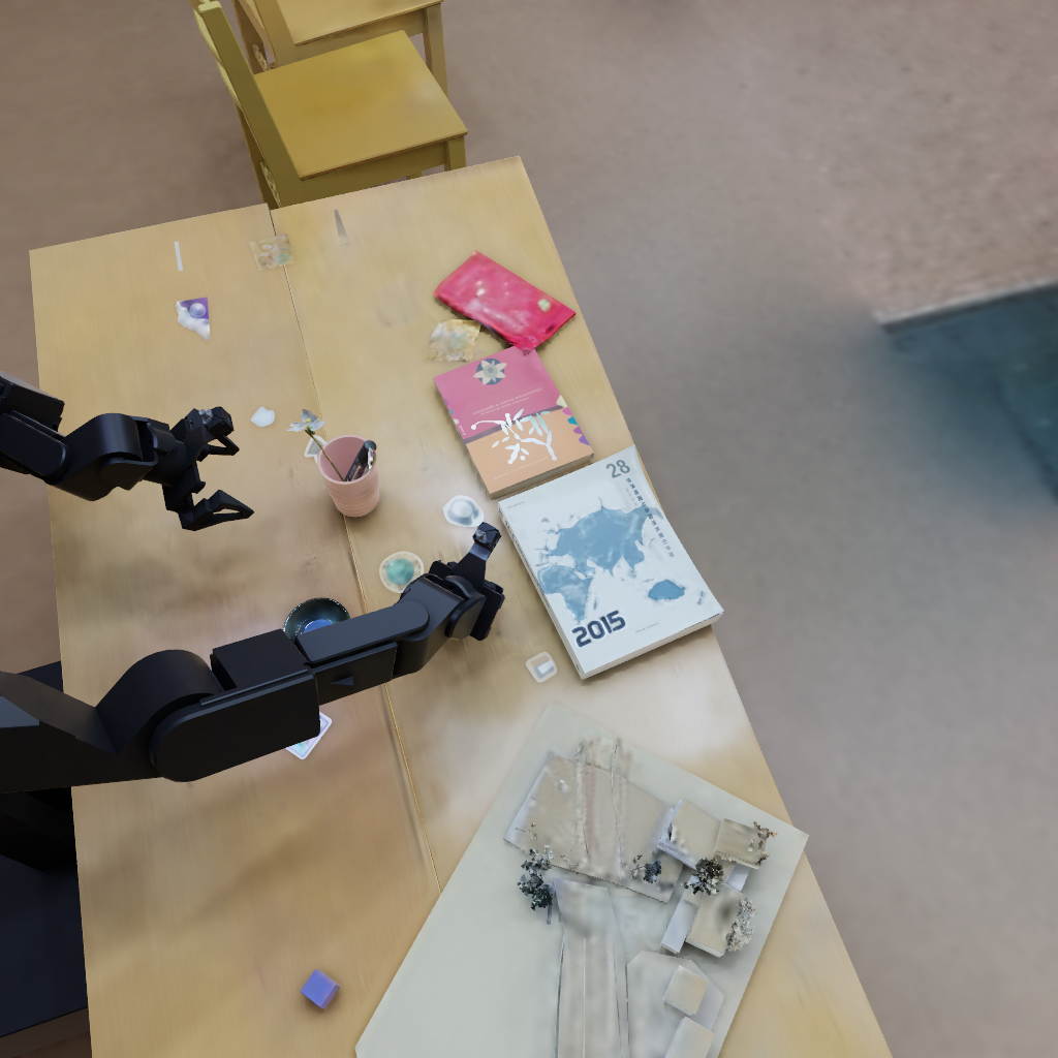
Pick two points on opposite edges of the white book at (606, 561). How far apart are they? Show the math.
Physical size ≈ 20.6 cm
Edge pixels: (539, 595), (672, 529)
Size in pixels = √((672 - 539)² + (595 - 529)²) = 148 px
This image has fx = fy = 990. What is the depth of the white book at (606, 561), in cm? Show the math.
Depth = focal length × physical size / size in pixels = 990 × 20.6 / 148 = 137.8 cm
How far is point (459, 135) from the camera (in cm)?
219.0
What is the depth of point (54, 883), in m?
1.637
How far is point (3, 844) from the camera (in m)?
1.486
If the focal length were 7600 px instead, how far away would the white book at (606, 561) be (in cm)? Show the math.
Depth = focal length × physical size / size in pixels = 7600 × 20.6 / 148 = 1057.8 cm
